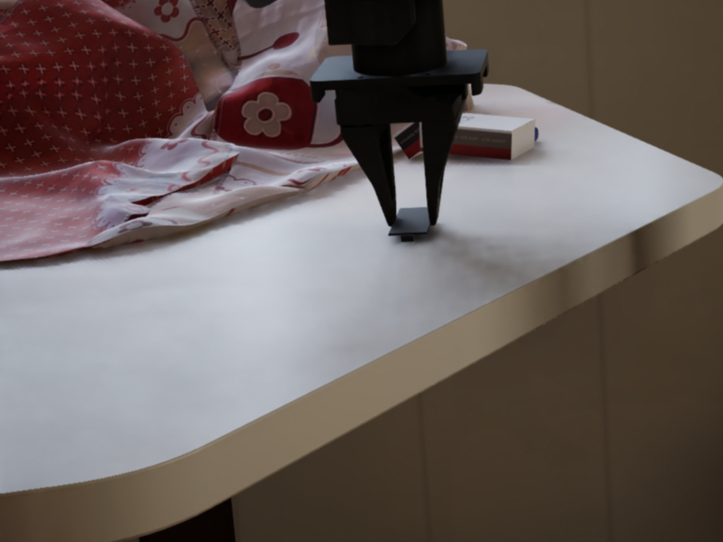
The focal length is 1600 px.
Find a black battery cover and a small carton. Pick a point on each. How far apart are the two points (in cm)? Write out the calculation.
Black battery cover: pixel (420, 219), depth ≈ 100.1 cm
Small carton: pixel (472, 134), depth ≈ 122.3 cm
Gap in the image plane ≈ 7.9 cm
Depth gap = 122.3 - 100.1 = 22.2 cm
Distance = sqrt(gap in the image plane^2 + depth gap^2) = sqrt(7.9^2 + 22.2^2) = 23.6 cm
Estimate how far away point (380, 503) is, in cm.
215.7
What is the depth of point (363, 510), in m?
2.154
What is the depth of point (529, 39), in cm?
206.8
